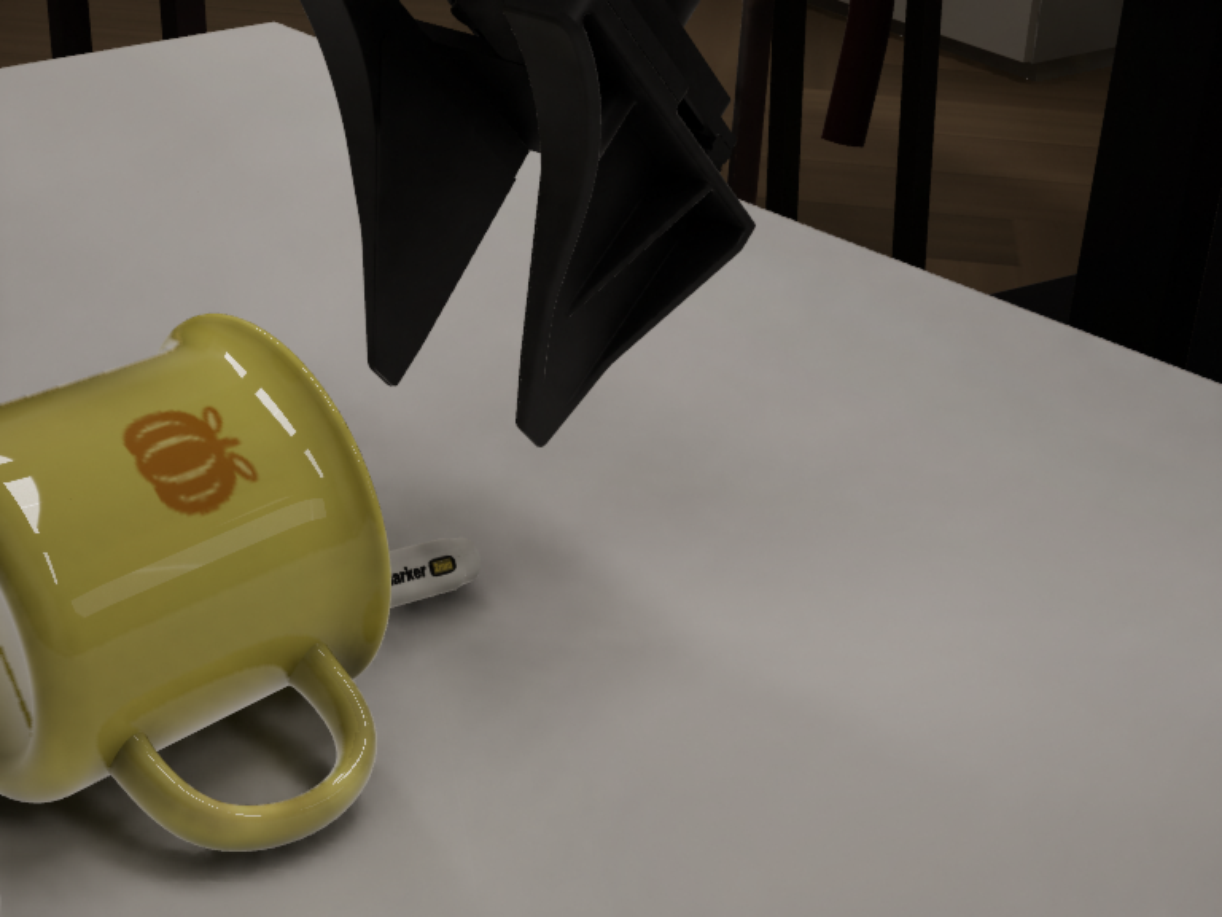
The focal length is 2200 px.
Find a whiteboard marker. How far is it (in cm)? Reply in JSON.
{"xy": [427, 570], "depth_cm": 58.8}
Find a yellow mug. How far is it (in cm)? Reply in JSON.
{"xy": [215, 532], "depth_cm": 48.2}
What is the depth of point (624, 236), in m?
0.558
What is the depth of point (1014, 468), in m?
0.698
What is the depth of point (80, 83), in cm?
100.2
